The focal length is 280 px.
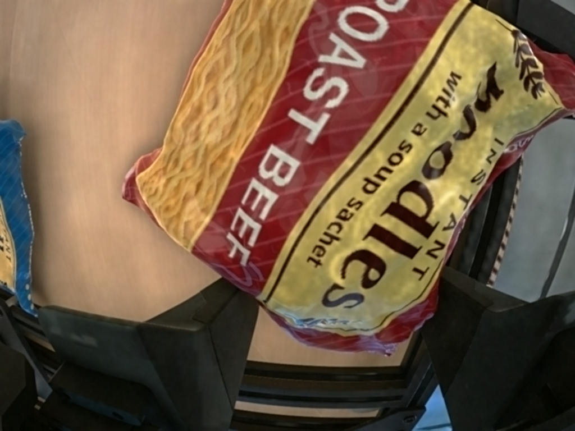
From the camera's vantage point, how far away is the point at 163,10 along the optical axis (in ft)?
0.288

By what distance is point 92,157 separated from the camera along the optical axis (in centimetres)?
11.2

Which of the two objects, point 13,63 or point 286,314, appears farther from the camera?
point 13,63

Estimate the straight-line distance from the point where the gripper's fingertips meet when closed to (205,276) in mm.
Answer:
60

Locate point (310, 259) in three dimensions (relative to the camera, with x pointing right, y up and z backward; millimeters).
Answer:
(5, -10, -61)

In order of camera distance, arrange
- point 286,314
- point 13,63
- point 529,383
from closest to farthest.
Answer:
1. point 529,383
2. point 286,314
3. point 13,63

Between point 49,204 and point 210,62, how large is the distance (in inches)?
5.30

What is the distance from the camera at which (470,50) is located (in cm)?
3.9

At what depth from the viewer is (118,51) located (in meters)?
0.094

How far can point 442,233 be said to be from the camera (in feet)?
0.190

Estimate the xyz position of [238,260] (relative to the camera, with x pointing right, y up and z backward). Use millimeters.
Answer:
(-12, -11, -71)

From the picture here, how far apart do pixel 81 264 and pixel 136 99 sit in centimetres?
10.1

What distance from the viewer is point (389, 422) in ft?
0.432

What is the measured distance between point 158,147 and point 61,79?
2.81 inches

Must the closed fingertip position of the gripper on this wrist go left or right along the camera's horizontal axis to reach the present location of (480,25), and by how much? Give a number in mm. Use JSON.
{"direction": "right", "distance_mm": 19}

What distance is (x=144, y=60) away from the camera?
0.096 meters

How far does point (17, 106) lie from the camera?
104 millimetres

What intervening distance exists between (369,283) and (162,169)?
0.228ft

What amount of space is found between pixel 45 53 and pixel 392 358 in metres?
0.255

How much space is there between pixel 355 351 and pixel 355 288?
0.036 metres

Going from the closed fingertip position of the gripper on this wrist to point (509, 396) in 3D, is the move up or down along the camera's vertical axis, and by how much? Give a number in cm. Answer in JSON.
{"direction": "down", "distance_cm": 1.8}

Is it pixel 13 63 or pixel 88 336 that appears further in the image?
pixel 13 63

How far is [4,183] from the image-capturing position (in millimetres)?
94

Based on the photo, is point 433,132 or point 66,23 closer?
point 433,132

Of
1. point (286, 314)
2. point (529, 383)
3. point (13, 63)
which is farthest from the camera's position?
point (13, 63)

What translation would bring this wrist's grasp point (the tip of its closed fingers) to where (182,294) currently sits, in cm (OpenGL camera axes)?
(-7.1, -1.7, -2.4)

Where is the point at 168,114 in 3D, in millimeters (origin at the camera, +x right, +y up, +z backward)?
(-48, 41, -103)
